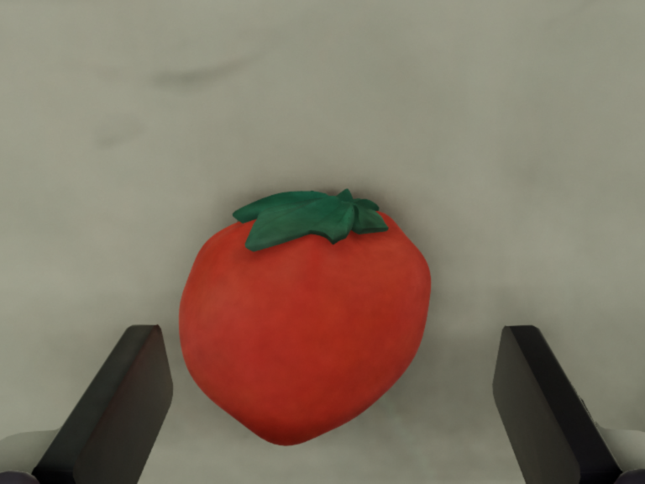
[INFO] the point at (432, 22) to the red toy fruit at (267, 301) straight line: 7.2 cm
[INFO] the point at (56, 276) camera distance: 13.7 cm
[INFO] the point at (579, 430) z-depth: 7.4 cm
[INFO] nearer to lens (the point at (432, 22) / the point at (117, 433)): the point at (117, 433)
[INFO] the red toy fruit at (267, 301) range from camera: 8.3 cm
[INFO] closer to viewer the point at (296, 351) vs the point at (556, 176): the point at (296, 351)
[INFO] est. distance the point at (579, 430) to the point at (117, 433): 7.8 cm
